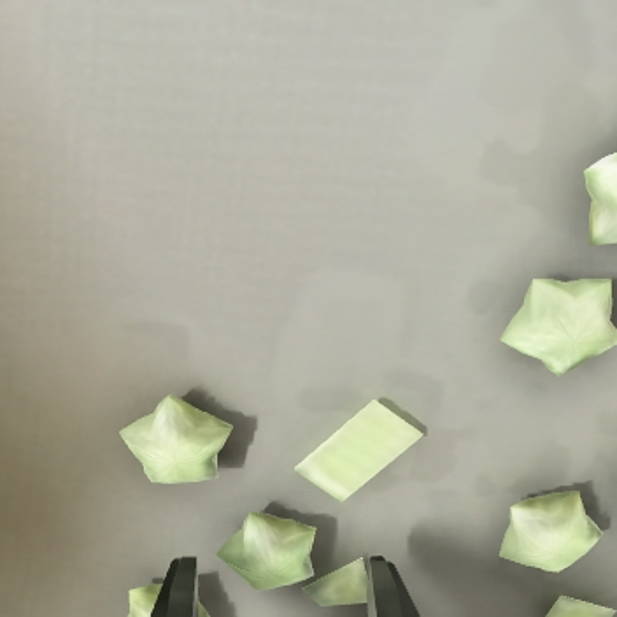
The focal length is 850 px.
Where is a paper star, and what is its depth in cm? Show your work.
Pixel: (263, 542)
Edge pixels: (219, 549), (309, 553)
Size in pixels = sqrt((309 - 219)**2 + (553 - 549)**2) = 90 px
Physical size ~ 1.4 cm
Distance = focal length * physical size / size in pixels = 850 * 1.4 / 90 = 13.2 cm
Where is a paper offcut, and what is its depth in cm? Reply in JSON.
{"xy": [332, 591], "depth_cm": 14.2}
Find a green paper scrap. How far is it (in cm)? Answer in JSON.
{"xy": [354, 453], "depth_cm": 12.8}
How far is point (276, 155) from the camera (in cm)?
10.9
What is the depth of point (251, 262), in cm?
11.6
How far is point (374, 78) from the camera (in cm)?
10.4
